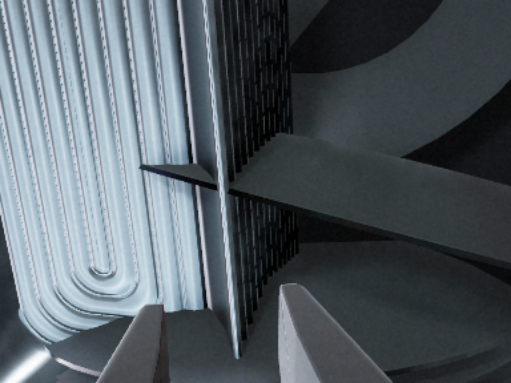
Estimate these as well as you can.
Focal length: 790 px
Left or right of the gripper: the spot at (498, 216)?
right
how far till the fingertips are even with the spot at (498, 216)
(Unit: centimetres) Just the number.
7.5
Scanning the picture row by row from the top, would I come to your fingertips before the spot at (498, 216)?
no
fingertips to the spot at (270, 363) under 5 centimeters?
no
